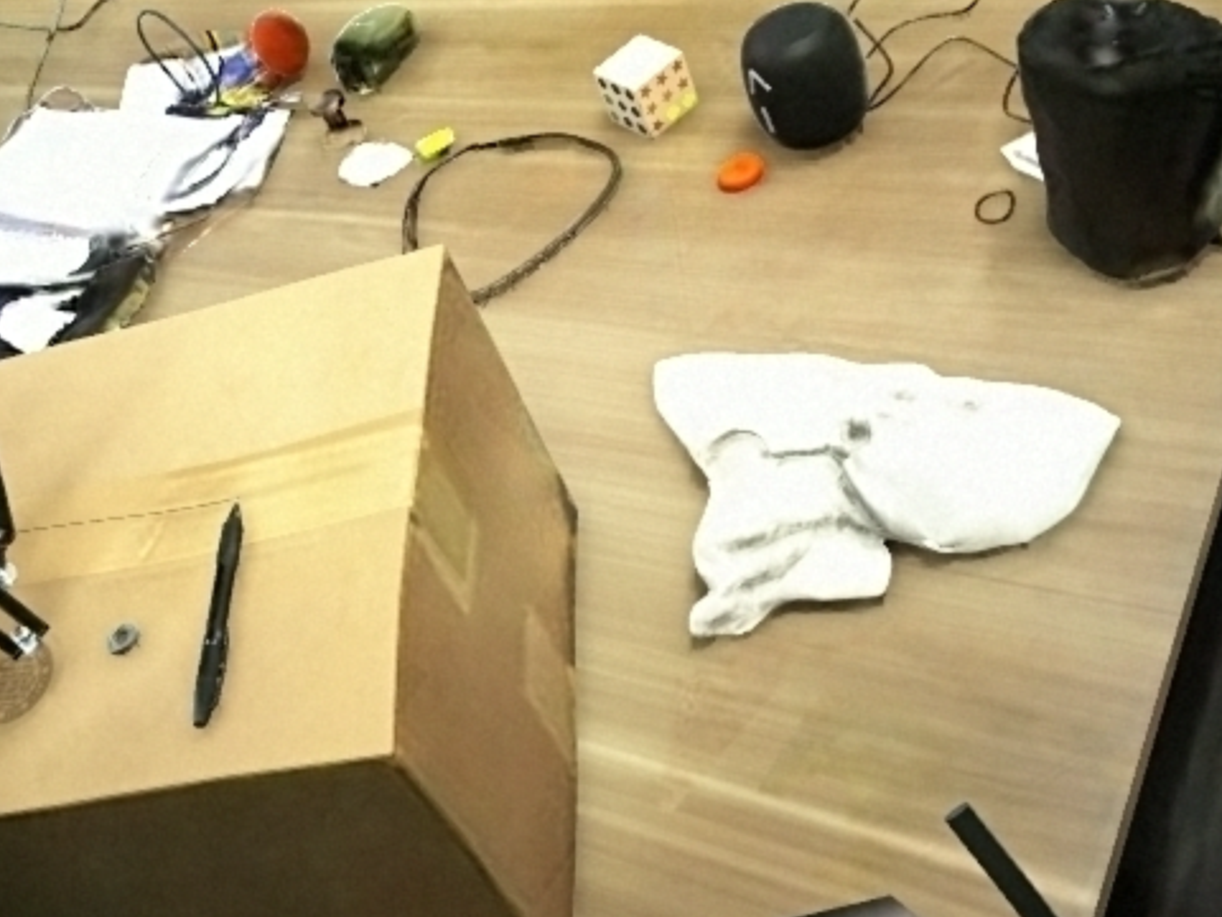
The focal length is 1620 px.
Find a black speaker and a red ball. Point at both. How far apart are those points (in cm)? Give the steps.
Black speaker: pixel (800, 82), depth ≈ 126.2 cm
Red ball: pixel (286, 31), depth ≈ 167.9 cm
Offset across the image ≈ 45.3 cm
Depth offset = 167.9 − 126.2 = 41.7 cm
Straight-line distance = √(offset across the image² + depth offset²) = √(45.3² + 41.7²) = 61.6 cm
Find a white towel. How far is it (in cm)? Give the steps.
Location: (925, 462)
Opposite edges: (710, 494), (1114, 434)
Apparent size = √((1114 − 710)² + (494 − 434)²) = 408 px
Physical size ≈ 25.6 cm
Depth = focal length × physical size ÷ apparent size = 1620 × 25.6 ÷ 408 = 101.6 cm
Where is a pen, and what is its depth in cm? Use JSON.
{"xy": [232, 531], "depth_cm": 86.2}
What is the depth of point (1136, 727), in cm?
88.5
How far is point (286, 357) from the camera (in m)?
0.96
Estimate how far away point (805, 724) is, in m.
0.96
